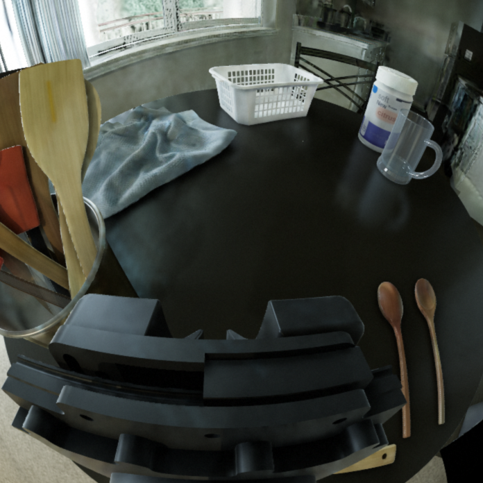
How far does the hand need to go straight ahead to be even with the flat wooden spatula at (x=53, y=135)?

The flat wooden spatula at (x=53, y=135) is 6.9 cm ahead.

tcp to the wooden spoon at (x=388, y=308) along the approach axis, how far

About 8.8 cm, forward only.

Fingertips to the point at (x=35, y=311): how far?

22.9 cm, roughly.

which direction should the robot hand go, and how much, to face the flat wooden spatula at (x=53, y=135) straight on

Needs 13.2 cm left and 12.6 cm up to point at the flat wooden spatula at (x=53, y=135).

